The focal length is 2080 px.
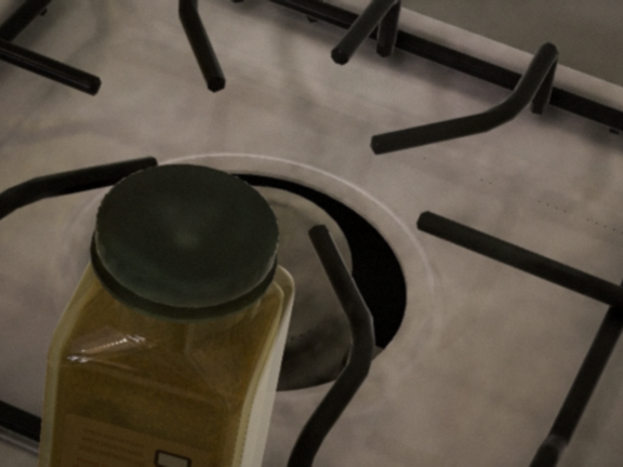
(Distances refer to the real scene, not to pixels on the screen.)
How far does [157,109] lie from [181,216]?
0.25 metres

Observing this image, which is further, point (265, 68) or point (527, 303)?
point (265, 68)

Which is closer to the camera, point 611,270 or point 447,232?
point 447,232

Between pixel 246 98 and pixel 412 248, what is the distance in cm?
9.2

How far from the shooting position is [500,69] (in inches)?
28.44

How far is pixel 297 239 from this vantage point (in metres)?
0.66

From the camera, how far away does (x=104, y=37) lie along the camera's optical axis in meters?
0.75

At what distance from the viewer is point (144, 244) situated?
470 millimetres

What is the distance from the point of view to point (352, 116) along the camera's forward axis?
73.6cm

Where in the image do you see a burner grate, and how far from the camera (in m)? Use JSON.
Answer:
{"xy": [369, 25], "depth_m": 0.689}

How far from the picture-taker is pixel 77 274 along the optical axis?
2.151 feet

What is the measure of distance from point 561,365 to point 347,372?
0.372 feet

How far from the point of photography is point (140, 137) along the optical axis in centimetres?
71.3

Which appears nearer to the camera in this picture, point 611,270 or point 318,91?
point 611,270

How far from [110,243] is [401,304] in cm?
29.2

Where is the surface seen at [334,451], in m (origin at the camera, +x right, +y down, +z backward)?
(0.007, 0.065, -0.619)

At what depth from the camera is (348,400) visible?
564 millimetres

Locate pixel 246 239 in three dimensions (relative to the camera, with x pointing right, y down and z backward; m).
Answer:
(-0.015, 0.001, -0.475)
